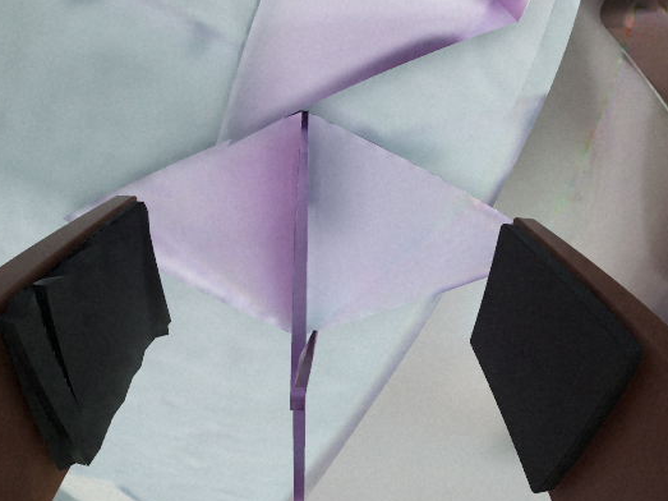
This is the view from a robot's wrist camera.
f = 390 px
Prompt: How far off is the spot at pixel (322, 44) from whoever took this picture?
A. 0.36 m
B. 0.08 m
C. 0.17 m
D. 0.77 m
Response: B. 0.08 m

Prompt: Depth estimate for the spot at pixel (418, 396), please.
A. 0.80 m
B. 1.48 m
Response: A. 0.80 m

Prompt: How far is the spot at pixel (548, 31) located from the spot at pixel (201, 86)?
A. 0.17 m
B. 0.05 m
C. 0.09 m
Response: C. 0.09 m

Prompt: What depth would a depth sensor at the camera report for the spot at pixel (101, 169)?
A. 0.06 m
B. 0.09 m
Response: B. 0.09 m

Prompt: How far away from the viewer does the spot at pixel (201, 86) sit?
A. 0.05 m
B. 0.22 m
C. 0.13 m
D. 0.08 m
Response: D. 0.08 m

Prompt: Say how far the spot at pixel (318, 26) is from the spot at pixel (418, 396).
A. 1.18 m
B. 0.83 m
C. 1.66 m
D. 2.35 m
Response: B. 0.83 m

Prompt: How far from the camera would you say the spot at pixel (548, 31) is?
A. 0.08 m
B. 0.12 m
C. 0.18 m
D. 0.05 m
Response: A. 0.08 m

Prompt: What depth would a depth sensor at the camera report for the spot at pixel (32, 166)?
A. 0.04 m
B. 0.09 m
Response: B. 0.09 m

